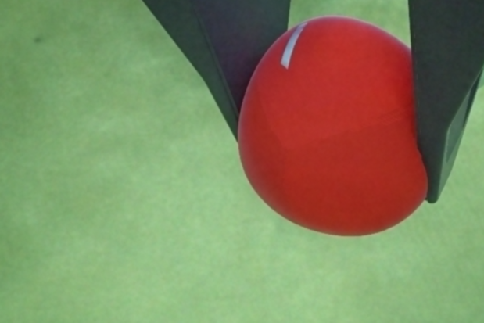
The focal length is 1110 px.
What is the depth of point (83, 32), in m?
0.391
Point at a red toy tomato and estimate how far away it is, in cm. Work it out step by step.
Position in the image: (365, 159)
Edges: (314, 18), (342, 236)
Apparent size = sqrt((342 - 314)^2 + (236 - 18)^2) = 220 px
Physical size: about 5.1 cm
Depth = focal length * physical size / apparent size = 1110 * 5.1 / 220 = 25.7 cm
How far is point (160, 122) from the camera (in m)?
0.357
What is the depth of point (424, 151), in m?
0.247
